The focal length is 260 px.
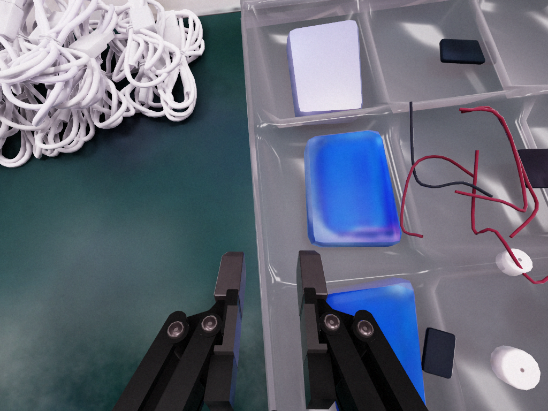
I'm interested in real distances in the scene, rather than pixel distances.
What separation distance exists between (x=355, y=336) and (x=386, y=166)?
0.12 m

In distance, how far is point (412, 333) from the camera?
14.0 cm

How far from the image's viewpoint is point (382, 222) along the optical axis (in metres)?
0.15

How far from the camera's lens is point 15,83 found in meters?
0.14

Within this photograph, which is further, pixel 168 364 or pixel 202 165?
pixel 202 165

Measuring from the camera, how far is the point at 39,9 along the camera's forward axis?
0.15 meters

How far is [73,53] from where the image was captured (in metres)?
0.15

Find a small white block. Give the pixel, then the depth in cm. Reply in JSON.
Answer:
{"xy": [332, 83], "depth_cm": 17.4}

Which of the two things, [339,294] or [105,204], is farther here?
[105,204]

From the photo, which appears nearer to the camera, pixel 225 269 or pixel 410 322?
pixel 225 269

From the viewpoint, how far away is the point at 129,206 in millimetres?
182

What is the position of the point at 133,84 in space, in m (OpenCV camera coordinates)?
(-0.093, -0.080, 0.171)

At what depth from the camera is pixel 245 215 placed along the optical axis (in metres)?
0.18

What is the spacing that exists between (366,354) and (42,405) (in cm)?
19.8

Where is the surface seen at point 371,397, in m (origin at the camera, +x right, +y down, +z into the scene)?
(0.025, 0.049, 0.066)

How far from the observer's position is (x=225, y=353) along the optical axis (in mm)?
75

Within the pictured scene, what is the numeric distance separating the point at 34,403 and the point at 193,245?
131 millimetres

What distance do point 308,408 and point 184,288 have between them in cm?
11.6
